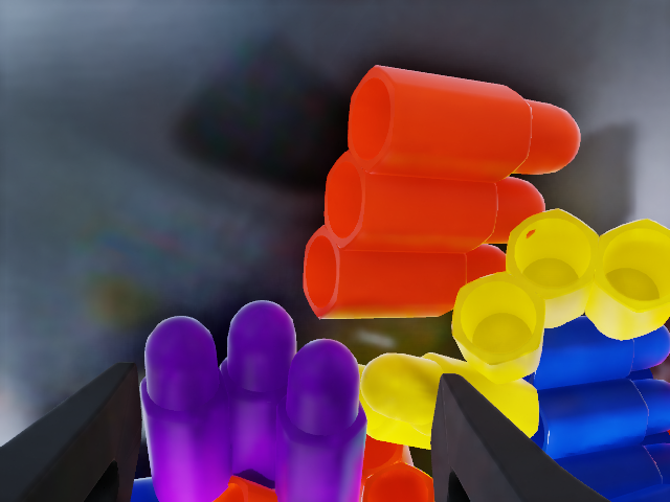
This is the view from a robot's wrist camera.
camera range to the red-orange block near <445, 187> (centimeters)	12
the yellow block near <548, 271> depth estimate (centimeters)	15
farther from lens, the surface at <372, 169> or the surface at <90, 417>	surface at <372, 169>
dist the red-orange block near <445, 187> to the purple block near <290, 397> (centimeters)	4
the surface at <587, 274> → the yellow block near <548, 271> length (centimeters)	2
point-to-point distance the surface at <225, 418>–the surface at <441, 469> (centimeters)	4
